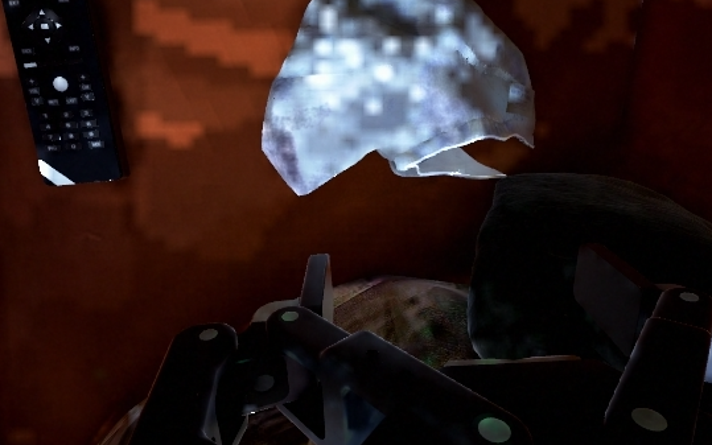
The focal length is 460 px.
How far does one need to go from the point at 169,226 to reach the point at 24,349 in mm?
158

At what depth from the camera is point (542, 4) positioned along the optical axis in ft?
1.254

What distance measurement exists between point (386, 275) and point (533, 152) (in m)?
0.171

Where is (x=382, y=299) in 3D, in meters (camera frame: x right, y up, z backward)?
(0.021, -0.059, -0.350)

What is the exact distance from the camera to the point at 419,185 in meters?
0.393

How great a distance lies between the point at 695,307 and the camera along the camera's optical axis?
0.107 meters

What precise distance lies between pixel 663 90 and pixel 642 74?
3.2 cm

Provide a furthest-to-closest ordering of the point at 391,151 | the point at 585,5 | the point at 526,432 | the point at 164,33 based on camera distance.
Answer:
the point at 585,5 > the point at 164,33 > the point at 391,151 > the point at 526,432

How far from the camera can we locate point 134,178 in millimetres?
363

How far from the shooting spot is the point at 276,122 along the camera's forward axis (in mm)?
294

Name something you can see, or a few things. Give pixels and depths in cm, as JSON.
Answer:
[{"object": "crumpled cloth", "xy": [357, 91], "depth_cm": 29.3}, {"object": "black remote control", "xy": [66, 94], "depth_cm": 33.3}]

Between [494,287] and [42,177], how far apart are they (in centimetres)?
32.2

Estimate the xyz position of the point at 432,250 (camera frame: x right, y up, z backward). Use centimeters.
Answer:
(6.9, -2.5, -40.7)

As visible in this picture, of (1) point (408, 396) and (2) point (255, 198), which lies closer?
(1) point (408, 396)

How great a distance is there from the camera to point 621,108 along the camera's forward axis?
42.1 centimetres

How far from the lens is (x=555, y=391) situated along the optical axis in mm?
86

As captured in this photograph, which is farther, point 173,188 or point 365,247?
point 365,247

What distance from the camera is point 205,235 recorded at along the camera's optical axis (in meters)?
0.378
